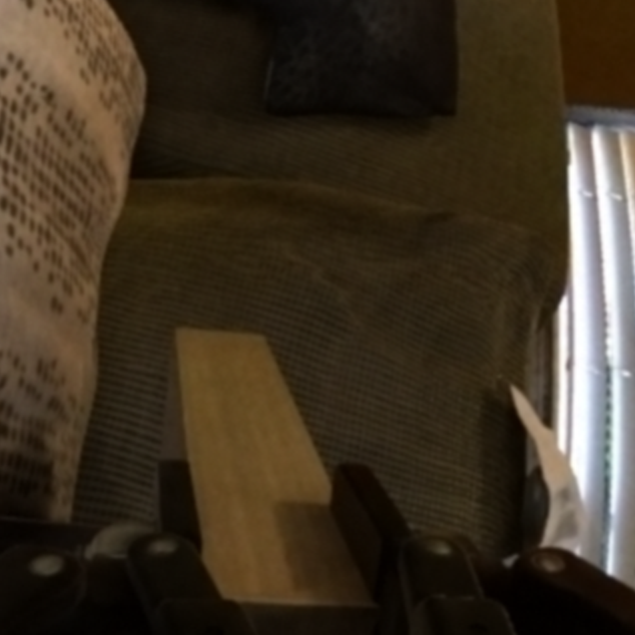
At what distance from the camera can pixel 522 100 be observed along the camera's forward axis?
0.745 m

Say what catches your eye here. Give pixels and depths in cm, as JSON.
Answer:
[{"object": "white napkin", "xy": [568, 516], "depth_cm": 54.4}]

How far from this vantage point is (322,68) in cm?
61.1

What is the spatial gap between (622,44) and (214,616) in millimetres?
1388

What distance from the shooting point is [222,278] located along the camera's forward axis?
49.0cm

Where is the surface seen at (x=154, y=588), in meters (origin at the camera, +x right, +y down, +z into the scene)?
(-0.022, 0.038, 0.103)

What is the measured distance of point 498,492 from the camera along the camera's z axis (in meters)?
0.506

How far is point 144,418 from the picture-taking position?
1.431 ft

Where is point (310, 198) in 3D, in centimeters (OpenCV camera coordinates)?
(-0.4, -8.6, 56.6)

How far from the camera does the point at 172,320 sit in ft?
1.549

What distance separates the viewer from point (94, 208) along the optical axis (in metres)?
0.362

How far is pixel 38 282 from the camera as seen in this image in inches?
11.78
